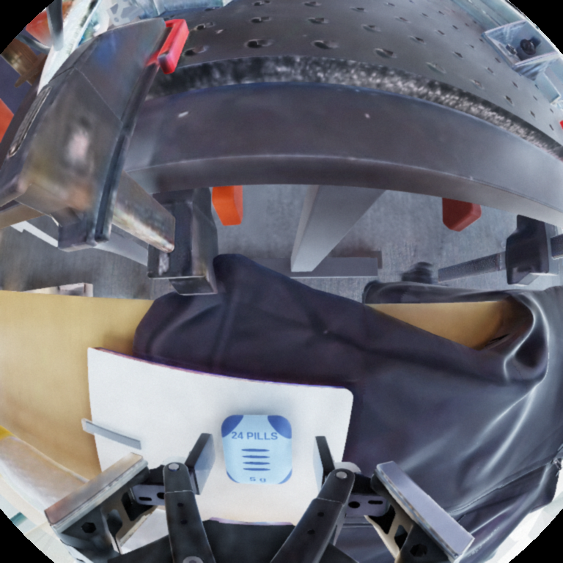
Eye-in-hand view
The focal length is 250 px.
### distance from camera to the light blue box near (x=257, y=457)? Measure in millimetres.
About 120 millimetres.

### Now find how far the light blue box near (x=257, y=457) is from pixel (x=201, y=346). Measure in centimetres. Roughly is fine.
About 8 centimetres.

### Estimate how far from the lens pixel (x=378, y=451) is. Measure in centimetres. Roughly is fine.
About 14 centimetres.

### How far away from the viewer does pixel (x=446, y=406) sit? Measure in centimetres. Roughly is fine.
About 13 centimetres.

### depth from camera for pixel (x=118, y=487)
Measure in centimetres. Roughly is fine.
About 6 centimetres.

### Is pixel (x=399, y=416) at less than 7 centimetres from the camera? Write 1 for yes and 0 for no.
0

